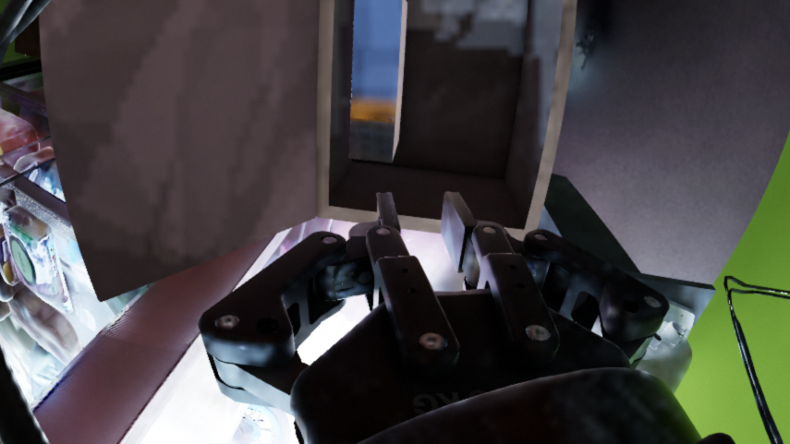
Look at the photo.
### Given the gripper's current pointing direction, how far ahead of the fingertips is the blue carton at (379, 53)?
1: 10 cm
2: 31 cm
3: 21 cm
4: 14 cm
3

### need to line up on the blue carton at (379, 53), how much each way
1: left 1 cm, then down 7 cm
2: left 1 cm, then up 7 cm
2

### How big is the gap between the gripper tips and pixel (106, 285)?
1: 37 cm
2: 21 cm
2

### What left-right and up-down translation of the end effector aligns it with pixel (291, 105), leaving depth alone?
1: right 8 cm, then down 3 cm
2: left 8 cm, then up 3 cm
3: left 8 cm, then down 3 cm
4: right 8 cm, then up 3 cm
2

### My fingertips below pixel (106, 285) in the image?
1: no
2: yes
1

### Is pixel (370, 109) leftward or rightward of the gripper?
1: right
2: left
2

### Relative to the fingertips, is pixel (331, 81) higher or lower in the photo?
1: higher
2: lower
1

